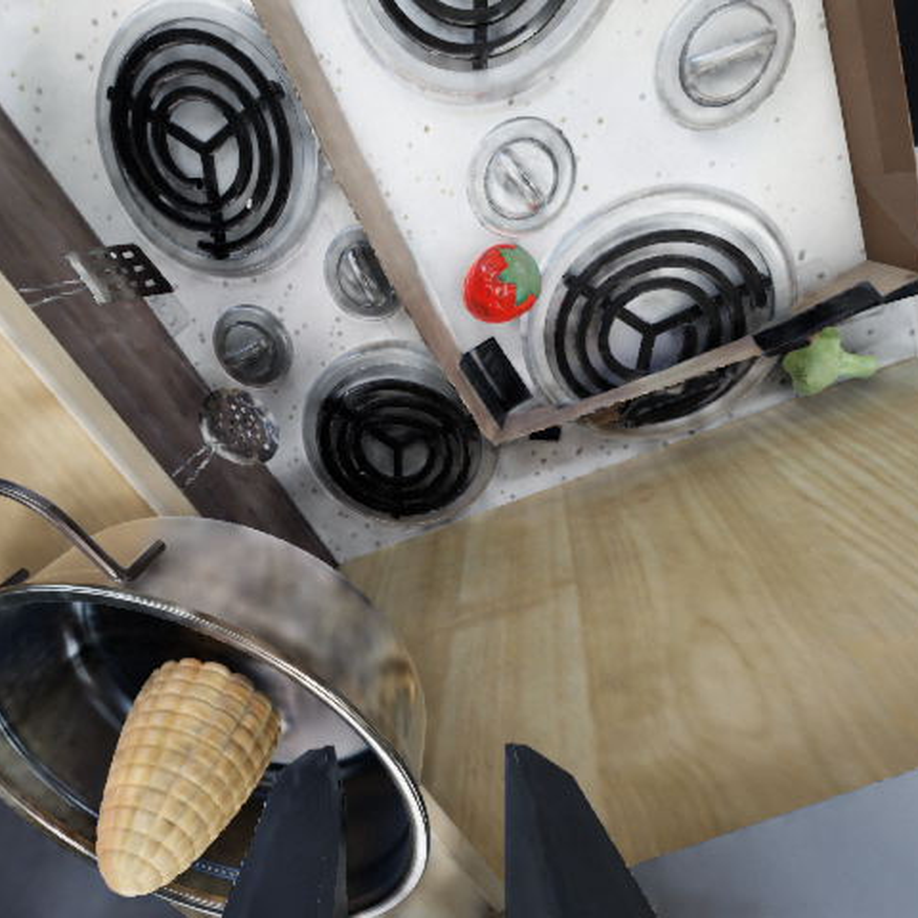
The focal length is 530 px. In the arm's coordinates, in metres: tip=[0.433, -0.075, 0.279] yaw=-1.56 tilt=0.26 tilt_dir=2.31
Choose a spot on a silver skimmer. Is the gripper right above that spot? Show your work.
Silver skimmer: pixel (251, 454)
Going straight down, the gripper lands at: (485, 364)
Gap right in the picture ≈ -0.117 m
Gap up in the picture ≈ -0.029 m
Picture right, in the arm's axes = (cos(yaw), sin(yaw)) = (cos(-1.56), sin(-1.56)) = (0.011, -1.000)
Picture up, in the arm's axes = (-sin(yaw), cos(yaw)) = (1.000, 0.011)
Move = gap right × picture right + gap up × picture up = -0.117 × (0.011, -1.000) + (-0.029) × (1.000, 0.011) = (-0.030, 0.117) m
Target = tip + move = (0.433, -0.075) + (-0.030, 0.117) = (0.403, 0.042) m
Distance to move = √((-0.030)² + 0.117²) = 0.121 m
Lined up (within 0.02 m)? 0.121 ≥ 0.02, so no
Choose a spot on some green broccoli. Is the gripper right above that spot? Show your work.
Green broccoli: pixel (823, 366)
Going straight down, the gripper lands at: (485, 364)
Gap right in the picture ≈ 0.169 m
Gap up in the picture ≈ 0.017 m
Picture right, in the arm's axes = (cos(yaw), sin(yaw)) = (cos(-1.56), sin(-1.56)) = (0.011, -1.000)
Picture up, in the arm's axes = (-sin(yaw), cos(yaw)) = (1.000, 0.011)
Move = gap right × picture right + gap up × picture up = 0.169 × (0.011, -1.000) + 0.017 × (1.000, 0.011) = (0.019, -0.169) m
Target = tip + move = (0.433, -0.075) + (0.019, -0.169) = (0.452, -0.244) m
Distance to move = √(0.019² + (-0.169)²) = 0.170 m
Lined up (within 0.02 m)? 0.170 ≥ 0.02, so no
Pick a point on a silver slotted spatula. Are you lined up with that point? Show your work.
Silver slotted spatula: pixel (87, 266)
Going straight down, the gripper lands at: (485, 364)
Gap right in the picture ≈ -0.179 m
Gap up in the picture ≈ 0.066 m
Picture right, in the arm's axes = (cos(yaw), sin(yaw)) = (cos(-1.56), sin(-1.56)) = (0.011, -1.000)
Picture up, in the arm's axes = (-sin(yaw), cos(yaw)) = (1.000, 0.011)
Move = gap right × picture right + gap up × picture up = -0.179 × (0.011, -1.000) + 0.066 × (1.000, 0.011) = (0.064, 0.180) m
Target = tip + move = (0.433, -0.075) + (0.064, 0.180) = (0.497, 0.105) m
Distance to move = √(0.064² + 0.180²) = 0.191 m
Lined up (within 0.02 m)? 0.191 ≥ 0.02, so no
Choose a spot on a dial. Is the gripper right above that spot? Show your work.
Dial: pixel (737, 56)
Going straight down, the gripper lands at: (485, 364)
Gap right in the picture ≈ 0.093 m
Gap up in the picture ≈ 0.146 m
Picture right, in the arm's axes = (cos(yaw), sin(yaw)) = (cos(-1.56), sin(-1.56)) = (0.011, -1.000)
Picture up, in the arm's axes = (-sin(yaw), cos(yaw)) = (1.000, 0.011)
Move = gap right × picture right + gap up × picture up = 0.093 × (0.011, -1.000) + 0.146 × (1.000, 0.011) = (0.147, -0.091) m
Target = tip + move = (0.433, -0.075) + (0.147, -0.091) = (0.580, -0.166) m
Distance to move = √(0.147² + (-0.091)²) = 0.173 m
Lined up (within 0.02 m)? 0.173 ≥ 0.02, so no
